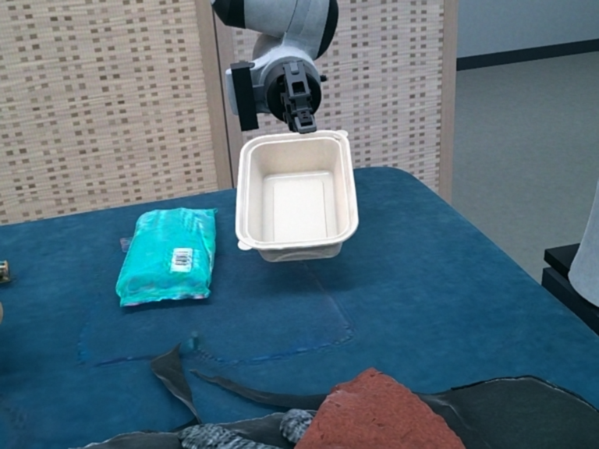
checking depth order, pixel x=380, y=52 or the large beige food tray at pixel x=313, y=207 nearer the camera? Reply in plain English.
I'd say the large beige food tray at pixel x=313, y=207.

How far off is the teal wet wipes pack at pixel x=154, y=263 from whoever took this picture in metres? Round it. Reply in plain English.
Around 0.7 m.

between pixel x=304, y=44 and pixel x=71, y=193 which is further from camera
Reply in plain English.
Pixel x=71, y=193 is more distant.

